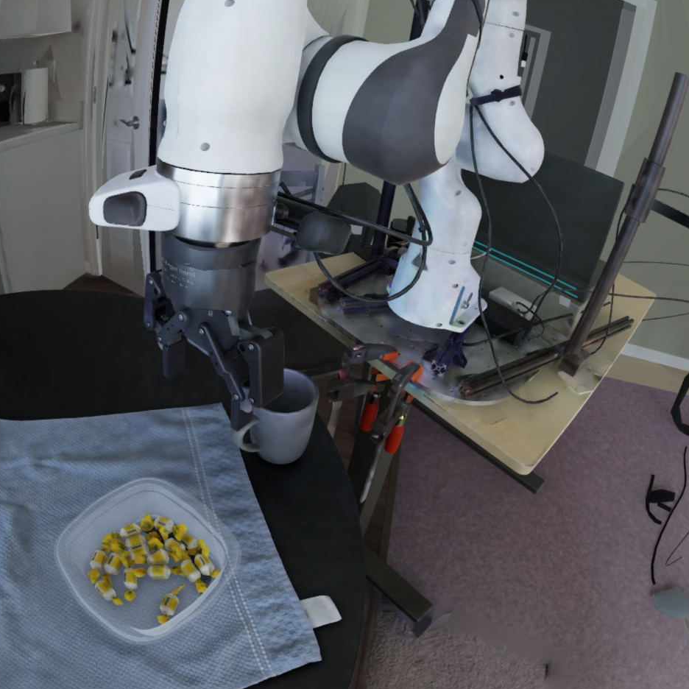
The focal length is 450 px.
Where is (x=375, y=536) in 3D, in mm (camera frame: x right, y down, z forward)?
(93, 607, 1332)

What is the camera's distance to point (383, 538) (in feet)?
4.362

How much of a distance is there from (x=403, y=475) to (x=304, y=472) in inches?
41.40

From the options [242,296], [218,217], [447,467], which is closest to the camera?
[218,217]

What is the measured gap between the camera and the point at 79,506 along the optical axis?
467 mm

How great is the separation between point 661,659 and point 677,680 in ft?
0.343

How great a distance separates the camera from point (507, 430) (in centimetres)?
68.4

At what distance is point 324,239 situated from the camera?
1.107 feet

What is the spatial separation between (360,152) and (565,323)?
827 millimetres

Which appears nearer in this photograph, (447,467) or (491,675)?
(491,675)

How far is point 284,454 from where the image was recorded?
57.1 cm

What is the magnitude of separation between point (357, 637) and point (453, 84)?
50.8 cm

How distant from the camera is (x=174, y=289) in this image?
0.304 m

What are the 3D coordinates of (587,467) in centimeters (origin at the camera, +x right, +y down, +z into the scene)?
(103.3, 54.1, 168.8)

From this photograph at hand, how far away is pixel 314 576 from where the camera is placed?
465 millimetres

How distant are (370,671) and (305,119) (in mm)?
1218

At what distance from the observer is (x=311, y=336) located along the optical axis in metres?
1.359

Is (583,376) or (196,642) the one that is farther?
(583,376)

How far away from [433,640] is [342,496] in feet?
2.717

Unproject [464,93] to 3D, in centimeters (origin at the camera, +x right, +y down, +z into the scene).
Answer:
(8.5, -17.8, 27.7)

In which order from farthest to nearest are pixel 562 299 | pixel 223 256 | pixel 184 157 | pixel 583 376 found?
1. pixel 562 299
2. pixel 583 376
3. pixel 223 256
4. pixel 184 157

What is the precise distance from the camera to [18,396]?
0.586m

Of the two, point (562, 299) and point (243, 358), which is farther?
point (562, 299)
